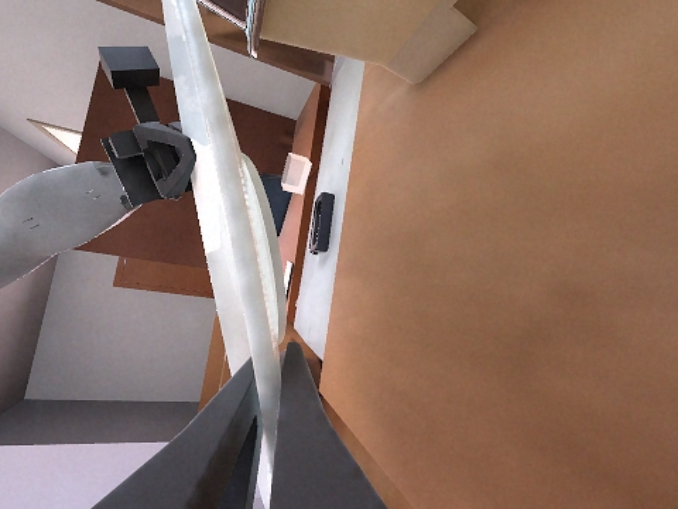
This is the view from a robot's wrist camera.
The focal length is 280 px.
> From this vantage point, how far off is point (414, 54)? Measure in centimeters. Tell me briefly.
Depth: 23.5 centimeters.
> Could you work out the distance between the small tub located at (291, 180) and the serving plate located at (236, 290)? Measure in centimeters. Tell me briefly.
roughly 77.2 centimeters
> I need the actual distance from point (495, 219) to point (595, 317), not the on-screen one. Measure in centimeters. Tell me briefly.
It comes to 6.7 centimeters.
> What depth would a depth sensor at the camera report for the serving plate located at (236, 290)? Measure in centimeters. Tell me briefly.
Looks like 22.4 centimeters.
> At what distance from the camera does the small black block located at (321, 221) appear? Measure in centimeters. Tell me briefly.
Estimated at 48.8 centimeters.
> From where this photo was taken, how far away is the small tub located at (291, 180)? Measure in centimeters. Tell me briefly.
The small tub located at (291, 180) sits about 93.7 centimeters away.
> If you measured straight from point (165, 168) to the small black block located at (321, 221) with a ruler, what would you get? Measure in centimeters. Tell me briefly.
Straight line: 27.6 centimeters.
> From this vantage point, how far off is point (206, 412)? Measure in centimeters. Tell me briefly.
I'd say 4.7 centimeters.
